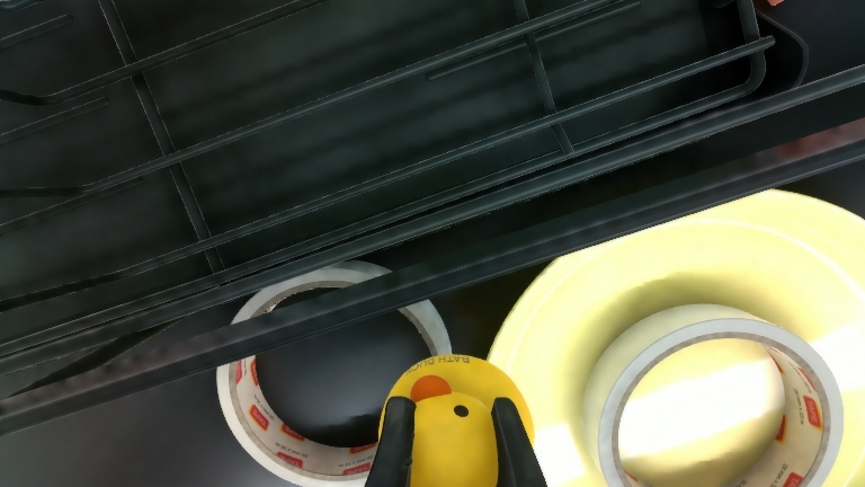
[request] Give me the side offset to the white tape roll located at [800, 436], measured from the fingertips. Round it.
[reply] right: 6 in
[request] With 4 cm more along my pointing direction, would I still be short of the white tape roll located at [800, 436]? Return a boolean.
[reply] false
